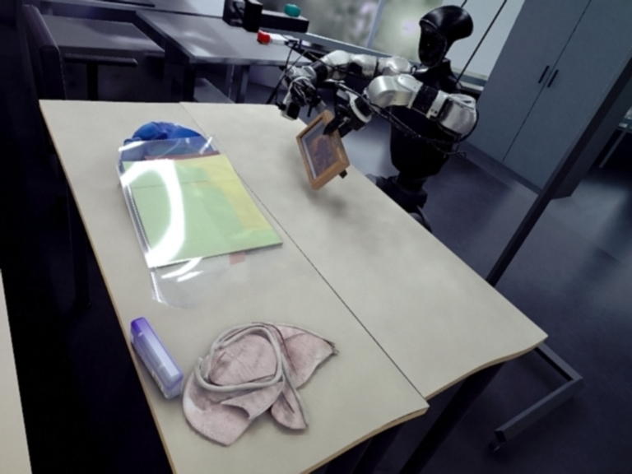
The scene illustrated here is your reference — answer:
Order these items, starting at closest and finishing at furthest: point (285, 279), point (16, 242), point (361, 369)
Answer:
1. point (361, 369)
2. point (285, 279)
3. point (16, 242)

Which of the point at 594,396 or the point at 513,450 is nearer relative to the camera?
the point at 513,450

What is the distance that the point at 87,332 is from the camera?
1.590 metres

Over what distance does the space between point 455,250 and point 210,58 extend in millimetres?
1719

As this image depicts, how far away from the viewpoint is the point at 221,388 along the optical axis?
25.29 inches

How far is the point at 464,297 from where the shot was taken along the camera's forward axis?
1.013 metres

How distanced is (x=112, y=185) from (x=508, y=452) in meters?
1.598

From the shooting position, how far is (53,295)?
1.679 m

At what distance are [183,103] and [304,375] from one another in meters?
1.101

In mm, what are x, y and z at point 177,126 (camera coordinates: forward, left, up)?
(1101, 341, 272)

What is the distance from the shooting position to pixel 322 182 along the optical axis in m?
1.137

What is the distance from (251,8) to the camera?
99.52 inches

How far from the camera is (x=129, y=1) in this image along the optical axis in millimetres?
2438

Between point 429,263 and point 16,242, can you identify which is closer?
point 429,263

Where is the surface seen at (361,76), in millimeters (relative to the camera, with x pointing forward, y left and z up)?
(1376, -140, 492)

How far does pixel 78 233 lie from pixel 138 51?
3.540ft

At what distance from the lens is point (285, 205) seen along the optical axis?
113.5 centimetres
